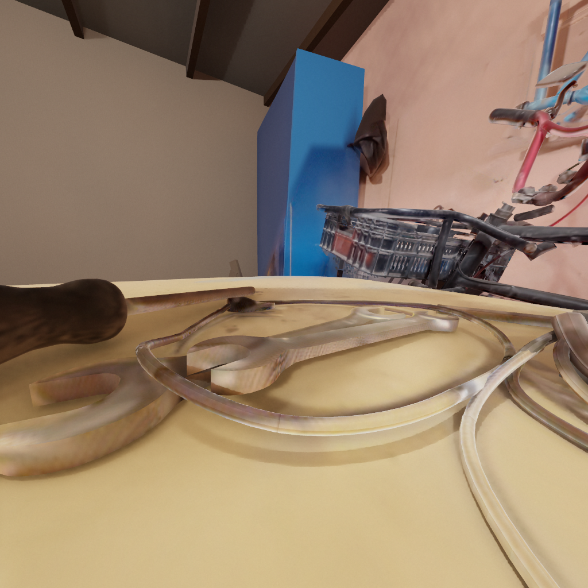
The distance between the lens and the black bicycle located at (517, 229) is fifty-seven centimetres.
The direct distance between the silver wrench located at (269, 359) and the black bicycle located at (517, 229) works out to seventy-seven centimetres.
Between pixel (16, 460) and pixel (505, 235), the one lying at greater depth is pixel (505, 235).
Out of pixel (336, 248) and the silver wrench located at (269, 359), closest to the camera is the silver wrench located at (269, 359).
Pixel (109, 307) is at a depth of seven centimetres.
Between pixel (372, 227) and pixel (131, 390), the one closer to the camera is pixel (131, 390).
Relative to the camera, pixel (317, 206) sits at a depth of ninety centimetres.
